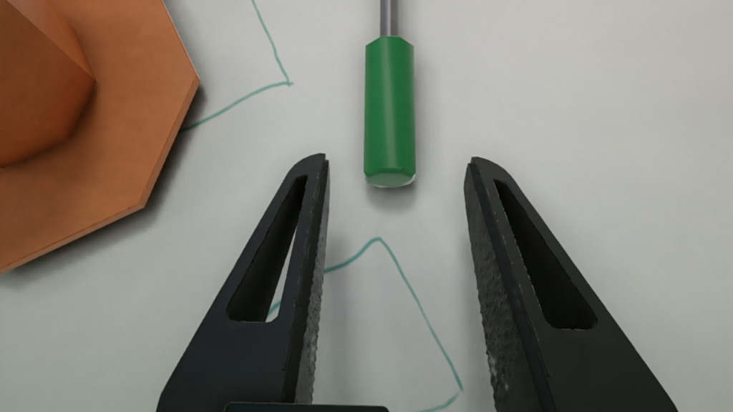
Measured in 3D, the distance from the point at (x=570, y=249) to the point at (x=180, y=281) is 11.7 cm.
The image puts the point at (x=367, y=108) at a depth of 14.4 cm.
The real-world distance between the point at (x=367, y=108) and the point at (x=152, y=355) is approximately 9.4 cm.
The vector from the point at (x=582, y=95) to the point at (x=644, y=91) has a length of 2.0 cm.
